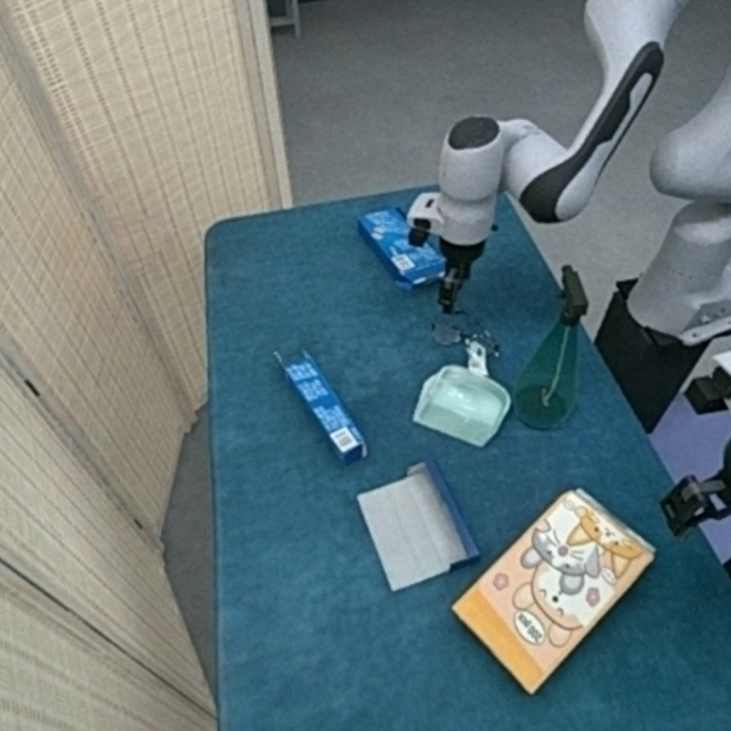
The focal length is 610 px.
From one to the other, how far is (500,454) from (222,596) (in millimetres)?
496

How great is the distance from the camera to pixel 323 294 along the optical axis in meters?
1.284

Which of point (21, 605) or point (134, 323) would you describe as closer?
point (21, 605)

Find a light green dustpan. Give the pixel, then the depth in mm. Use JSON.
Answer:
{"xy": [468, 396], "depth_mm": 1124}

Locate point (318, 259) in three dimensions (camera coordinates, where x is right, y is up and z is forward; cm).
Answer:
(-10.7, 23.8, 134.7)

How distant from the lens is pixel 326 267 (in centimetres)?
133.1

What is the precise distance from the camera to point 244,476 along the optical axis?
3.418ft

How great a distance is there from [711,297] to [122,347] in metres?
1.237

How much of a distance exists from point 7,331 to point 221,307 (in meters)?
0.411

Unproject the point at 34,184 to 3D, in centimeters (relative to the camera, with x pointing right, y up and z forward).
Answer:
(-59.1, 32.3, 104.6)

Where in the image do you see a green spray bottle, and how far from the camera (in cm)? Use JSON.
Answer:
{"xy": [538, 399], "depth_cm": 100.9}

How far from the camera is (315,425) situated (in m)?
1.097

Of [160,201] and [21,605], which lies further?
[160,201]

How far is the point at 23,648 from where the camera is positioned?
593 millimetres

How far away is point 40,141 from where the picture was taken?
41.82 inches

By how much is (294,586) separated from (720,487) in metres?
0.596

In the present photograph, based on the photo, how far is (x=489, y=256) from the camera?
4.390ft

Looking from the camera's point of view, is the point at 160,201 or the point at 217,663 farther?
the point at 160,201

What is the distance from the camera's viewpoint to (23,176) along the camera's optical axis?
1012 mm
